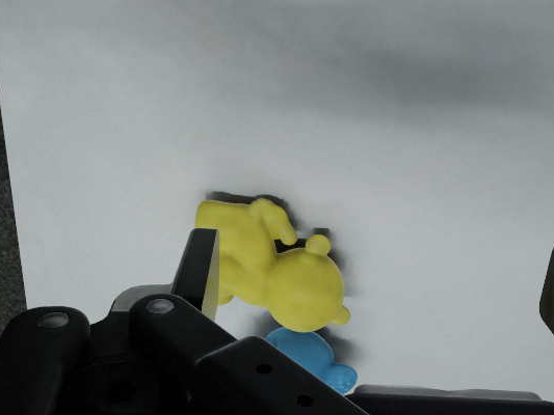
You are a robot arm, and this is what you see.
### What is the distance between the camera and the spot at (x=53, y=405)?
Looks like 91 millimetres.

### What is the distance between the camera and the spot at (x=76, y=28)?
Looks like 273 millimetres.

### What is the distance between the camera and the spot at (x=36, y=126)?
Looks like 307 millimetres.

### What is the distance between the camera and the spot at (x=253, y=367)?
Looks like 89 millimetres.

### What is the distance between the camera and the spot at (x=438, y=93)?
Looks like 279 millimetres.

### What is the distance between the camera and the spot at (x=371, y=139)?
Looks like 296 millimetres.

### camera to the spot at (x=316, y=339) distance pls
I'd say 365 millimetres.

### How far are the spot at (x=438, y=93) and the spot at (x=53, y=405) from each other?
Straight line: 231 millimetres.

